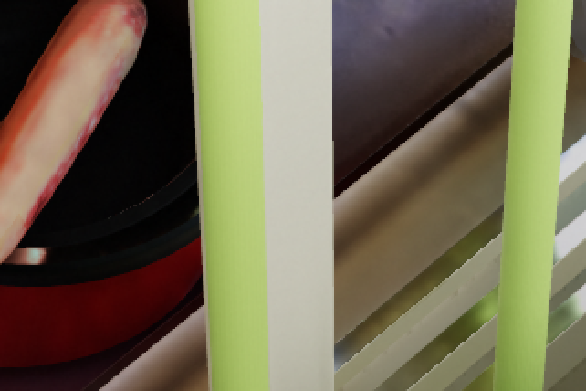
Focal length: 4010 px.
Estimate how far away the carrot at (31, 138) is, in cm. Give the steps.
Physical size ≈ 3.9 cm
Opposite edges: (3, 122), (72, 163)
Size in pixels = √((72 − 3)² + (163 − 122)²) = 80 px
Depth = focal length × physical size / size in pixels = 4010 × 3.9 / 80 = 195.5 cm
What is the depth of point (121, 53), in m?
2.055
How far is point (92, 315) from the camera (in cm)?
199.8
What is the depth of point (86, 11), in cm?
206.6
